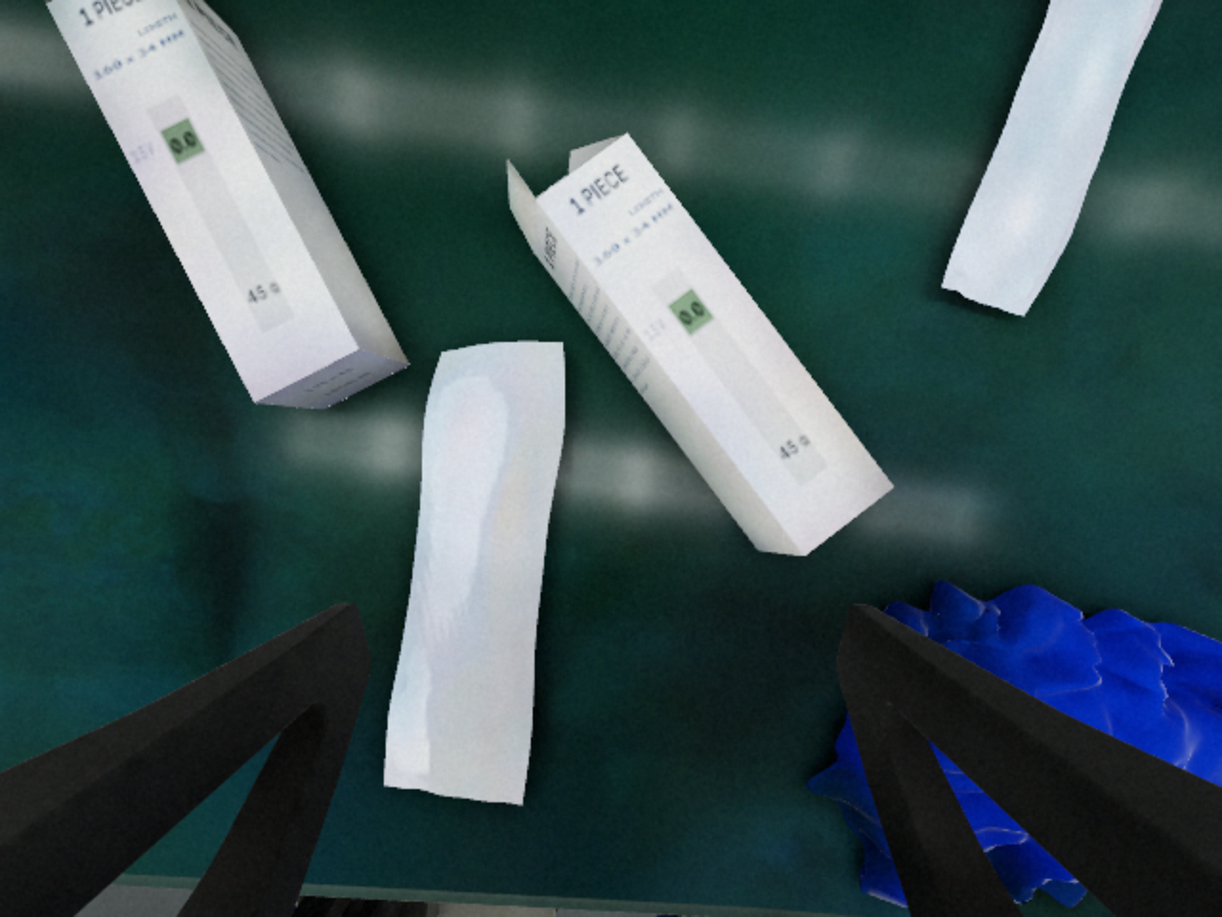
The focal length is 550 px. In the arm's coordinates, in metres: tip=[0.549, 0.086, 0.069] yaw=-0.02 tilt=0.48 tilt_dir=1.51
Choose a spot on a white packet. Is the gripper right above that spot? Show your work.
White packet: pixel (482, 423)
Spot straight below the gripper: (600, 533)
Error right in the picture ≈ -0.046 m
Error up in the picture ≈ 0.046 m
Picture right, in the arm's axes = (cos(yaw), sin(yaw)) = (cos(-0.02), sin(-0.02)) = (1.000, -0.020)
Picture up, in the arm's axes = (-sin(yaw), cos(yaw)) = (0.020, 1.000)
Move = error right × picture right + error up × picture up = -0.046 × (1.000, -0.020) + 0.046 × (0.020, 1.000) = (-0.045, 0.047) m
Target = tip + move = (0.549, 0.086) + (-0.045, 0.047) = (0.504, 0.133) m
Distance to move = √((-0.045)² + 0.047²) = 0.065 m
Lined up (within 0.02 m)? 0.065 ≥ 0.02, so no
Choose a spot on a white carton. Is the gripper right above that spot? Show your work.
White carton: pixel (193, 140)
Spot straight below the gripper: (600, 533)
Error right in the picture ≈ -0.146 m
Error up in the picture ≈ 0.145 m
Picture right, in the arm's axes = (cos(yaw), sin(yaw)) = (cos(-0.02), sin(-0.02)) = (1.000, -0.020)
Picture up, in the arm's axes = (-sin(yaw), cos(yaw)) = (0.020, 1.000)
Move = error right × picture right + error up × picture up = -0.146 × (1.000, -0.020) + 0.145 × (0.020, 1.000) = (-0.143, 0.148) m
Target = tip + move = (0.549, 0.086) + (-0.143, 0.148) = (0.406, 0.234) m
Distance to move = √((-0.143)² + 0.148²) = 0.206 m
Lined up (within 0.02 m)? 0.206 ≥ 0.02, so no
